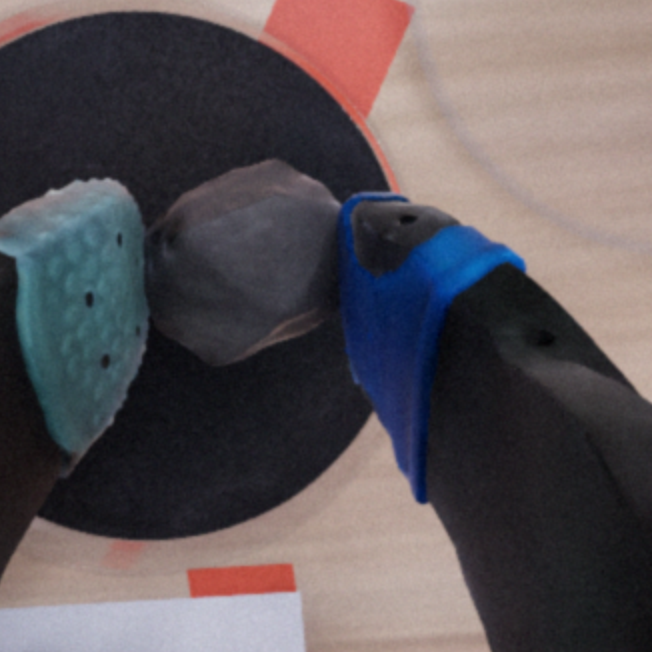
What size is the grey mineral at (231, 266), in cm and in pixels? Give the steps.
Physical span ≈ 2.5 cm
Opposite edges: (146, 301), (335, 224)
Span in the image = √((335 − 146)² + (301 − 224)²) = 204 px
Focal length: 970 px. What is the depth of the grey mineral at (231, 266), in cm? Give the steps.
Distance = focal length × physical span ÷ span in the image = 970 × 2.5 ÷ 204 = 11.9 cm
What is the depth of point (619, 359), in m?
0.159
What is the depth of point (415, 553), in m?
0.165
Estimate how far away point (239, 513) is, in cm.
16.3
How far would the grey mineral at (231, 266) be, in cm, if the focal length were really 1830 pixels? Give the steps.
Distance = focal length × physical span ÷ span in the image = 1830 × 2.5 ÷ 204 = 22.4 cm
